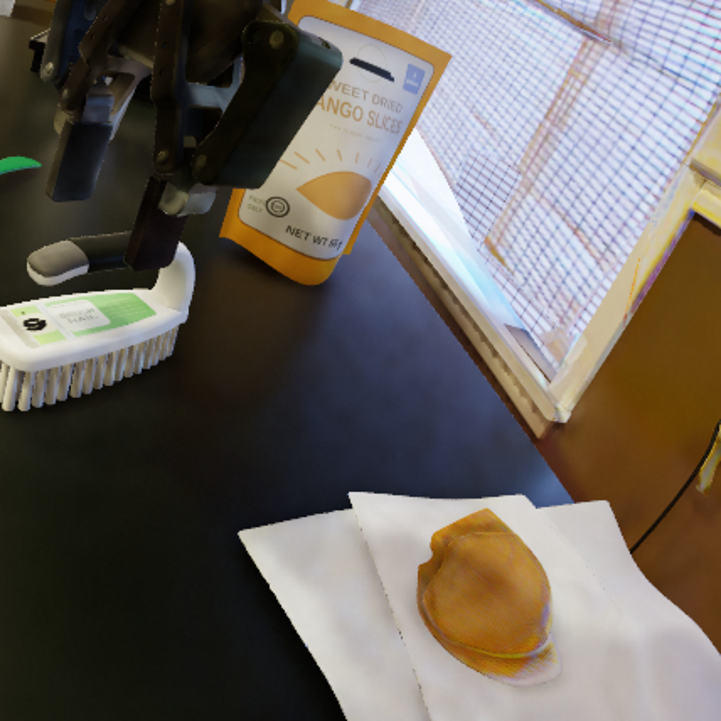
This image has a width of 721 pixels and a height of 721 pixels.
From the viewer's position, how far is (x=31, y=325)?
250 millimetres

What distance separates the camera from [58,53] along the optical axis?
23.8cm

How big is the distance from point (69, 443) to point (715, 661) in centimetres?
30.9

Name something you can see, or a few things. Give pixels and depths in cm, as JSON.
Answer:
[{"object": "brown food", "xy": [474, 570], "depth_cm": 26.3}]

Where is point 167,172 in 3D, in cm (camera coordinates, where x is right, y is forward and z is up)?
(-6.6, 21.5, 6.4)

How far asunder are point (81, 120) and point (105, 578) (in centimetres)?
17.9

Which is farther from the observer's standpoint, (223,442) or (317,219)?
(317,219)

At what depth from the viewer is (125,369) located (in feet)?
0.98

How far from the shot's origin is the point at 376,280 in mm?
547

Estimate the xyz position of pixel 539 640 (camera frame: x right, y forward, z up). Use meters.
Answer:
(0.072, 0.247, -0.113)

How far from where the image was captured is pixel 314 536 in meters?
0.25

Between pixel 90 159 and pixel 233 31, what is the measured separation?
0.10m

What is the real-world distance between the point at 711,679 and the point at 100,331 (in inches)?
12.55

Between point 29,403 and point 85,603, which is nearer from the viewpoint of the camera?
point 85,603

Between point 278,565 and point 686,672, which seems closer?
point 278,565

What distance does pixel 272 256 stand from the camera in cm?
46.7

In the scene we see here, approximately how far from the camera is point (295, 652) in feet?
0.69

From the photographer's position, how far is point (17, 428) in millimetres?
242
